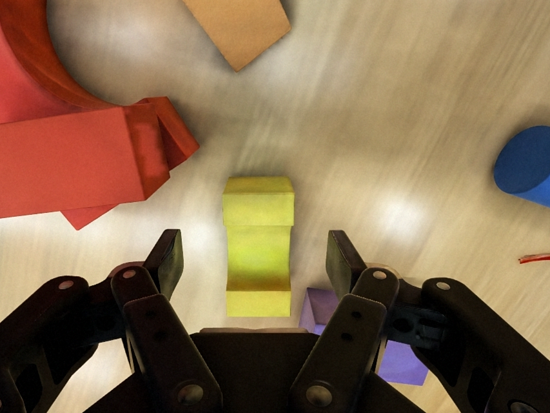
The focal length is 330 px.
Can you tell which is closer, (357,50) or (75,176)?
(75,176)

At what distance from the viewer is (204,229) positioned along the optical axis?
0.703 ft

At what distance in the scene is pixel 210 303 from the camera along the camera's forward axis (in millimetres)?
233

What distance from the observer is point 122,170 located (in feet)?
0.406

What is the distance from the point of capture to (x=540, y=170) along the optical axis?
0.578 feet

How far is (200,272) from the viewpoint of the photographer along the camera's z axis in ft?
0.737

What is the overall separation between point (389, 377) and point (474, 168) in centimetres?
13.7

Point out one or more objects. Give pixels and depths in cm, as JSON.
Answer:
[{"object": "blue cylinder block", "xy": [536, 150], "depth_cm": 18.2}, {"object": "yellow block", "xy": [257, 217], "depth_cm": 17.2}, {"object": "small red block", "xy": [15, 177], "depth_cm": 12.3}]

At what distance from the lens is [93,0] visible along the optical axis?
6.65 inches

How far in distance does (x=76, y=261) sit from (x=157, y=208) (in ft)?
0.233

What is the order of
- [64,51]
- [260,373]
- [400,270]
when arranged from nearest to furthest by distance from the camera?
[260,373] < [64,51] < [400,270]

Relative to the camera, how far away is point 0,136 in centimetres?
11.8

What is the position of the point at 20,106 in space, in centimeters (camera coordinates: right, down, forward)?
(-12.0, -4.7, 15.0)

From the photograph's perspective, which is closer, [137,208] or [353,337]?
[353,337]

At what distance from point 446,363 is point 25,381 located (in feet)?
0.403

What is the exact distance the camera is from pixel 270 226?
0.188 meters

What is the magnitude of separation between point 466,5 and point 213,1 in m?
0.131

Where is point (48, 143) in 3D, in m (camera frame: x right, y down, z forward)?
(-0.085, -0.024, 0.120)
